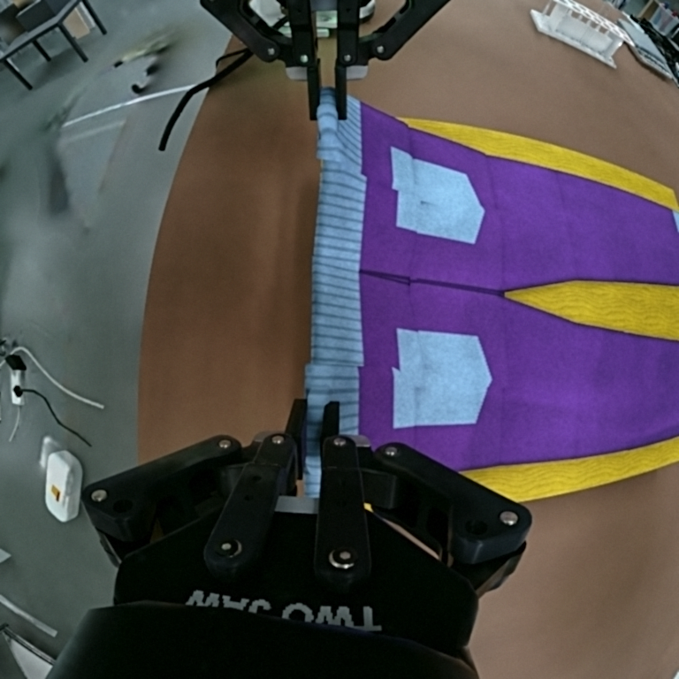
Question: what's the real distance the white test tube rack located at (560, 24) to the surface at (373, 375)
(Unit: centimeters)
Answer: about 84.7 cm

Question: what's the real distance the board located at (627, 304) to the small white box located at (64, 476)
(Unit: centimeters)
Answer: about 159.2 cm

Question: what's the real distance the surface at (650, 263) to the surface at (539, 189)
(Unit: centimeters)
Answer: about 16.6 cm

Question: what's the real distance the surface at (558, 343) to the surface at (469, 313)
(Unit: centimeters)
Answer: about 9.3 cm

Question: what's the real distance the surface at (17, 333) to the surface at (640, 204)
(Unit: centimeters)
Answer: about 201.7 cm

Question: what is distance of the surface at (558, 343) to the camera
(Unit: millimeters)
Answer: about 252 mm

